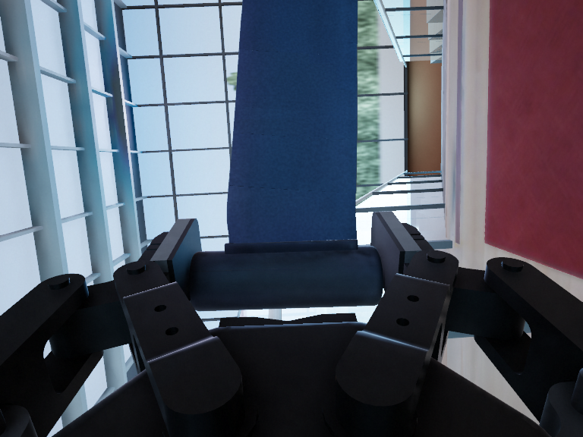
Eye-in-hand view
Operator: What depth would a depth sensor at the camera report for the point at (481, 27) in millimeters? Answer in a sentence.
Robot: From the viewpoint of this photo, the point at (481, 27) is 1631 millimeters away.
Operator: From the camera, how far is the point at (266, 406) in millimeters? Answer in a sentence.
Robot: Judging by eye, the point at (266, 406) is 65 millimeters from the camera.
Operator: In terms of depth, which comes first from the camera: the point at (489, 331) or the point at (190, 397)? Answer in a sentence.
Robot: In the comparison between the point at (489, 331) and the point at (190, 397), the closer to the camera is the point at (190, 397).
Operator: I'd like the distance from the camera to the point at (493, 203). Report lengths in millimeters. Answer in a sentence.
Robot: The point at (493, 203) has a depth from the camera of 1612 millimeters.
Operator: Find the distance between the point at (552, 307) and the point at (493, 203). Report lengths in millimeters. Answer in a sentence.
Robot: In the real scene, the point at (552, 307) and the point at (493, 203) are separated by 1712 millimeters, point to point.
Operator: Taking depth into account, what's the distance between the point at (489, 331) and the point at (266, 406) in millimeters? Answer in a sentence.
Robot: In the real scene, the point at (489, 331) and the point at (266, 406) are separated by 70 millimeters, point to point.
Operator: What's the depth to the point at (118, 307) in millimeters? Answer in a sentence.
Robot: In camera coordinates, the point at (118, 307) has a depth of 104 millimeters.
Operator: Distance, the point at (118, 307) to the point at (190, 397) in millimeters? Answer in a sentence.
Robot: The segment joining the point at (118, 307) and the point at (190, 397) has a length of 57 millimeters.
